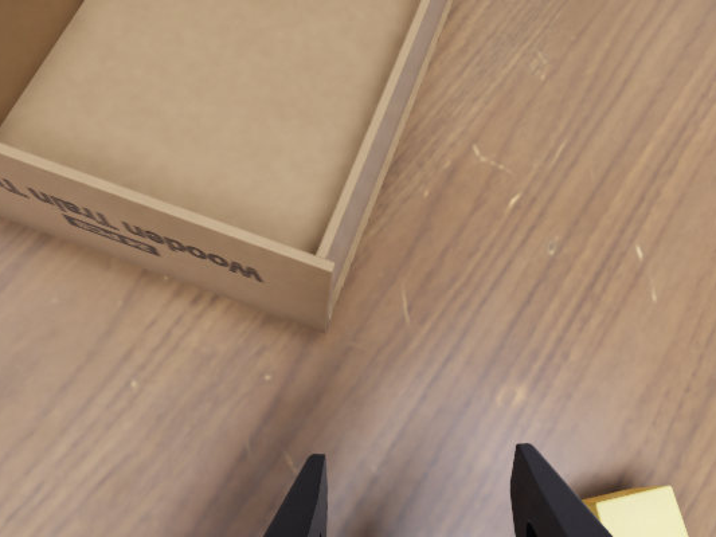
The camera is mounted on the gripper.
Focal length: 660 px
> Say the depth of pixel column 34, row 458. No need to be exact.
Approx. 22 cm.
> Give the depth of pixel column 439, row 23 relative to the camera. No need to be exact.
Approx. 29 cm.
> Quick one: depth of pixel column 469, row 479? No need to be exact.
Approx. 22 cm.
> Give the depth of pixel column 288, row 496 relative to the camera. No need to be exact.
Approx. 12 cm.
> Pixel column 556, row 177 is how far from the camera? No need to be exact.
Approx. 27 cm.
